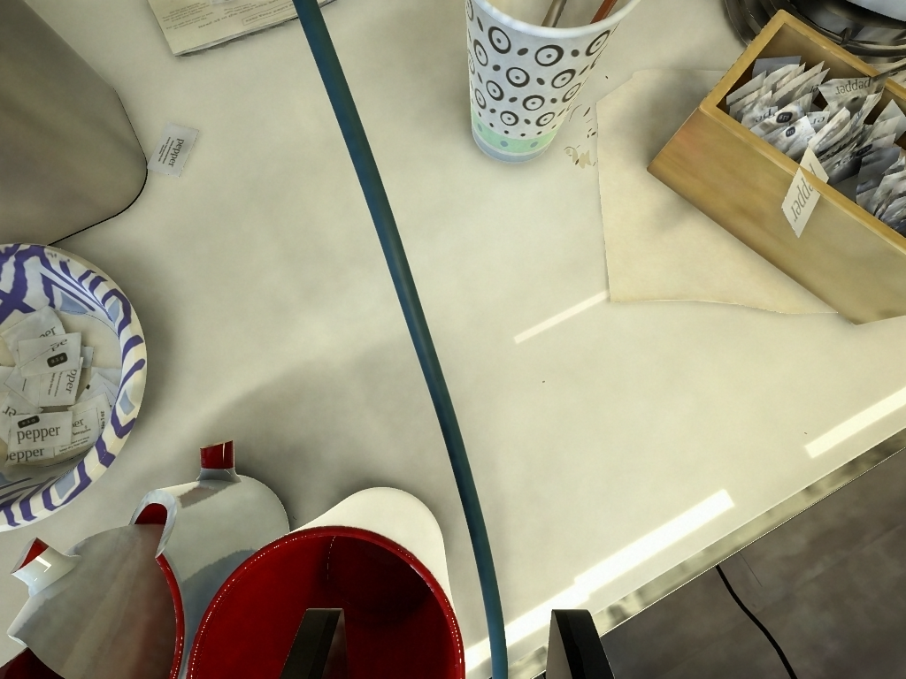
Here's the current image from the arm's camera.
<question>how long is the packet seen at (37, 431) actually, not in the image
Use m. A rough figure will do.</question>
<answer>About 0.04 m</answer>
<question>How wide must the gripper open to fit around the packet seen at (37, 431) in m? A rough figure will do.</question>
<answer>About 0.02 m</answer>
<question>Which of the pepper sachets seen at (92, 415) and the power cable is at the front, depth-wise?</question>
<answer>The power cable</answer>
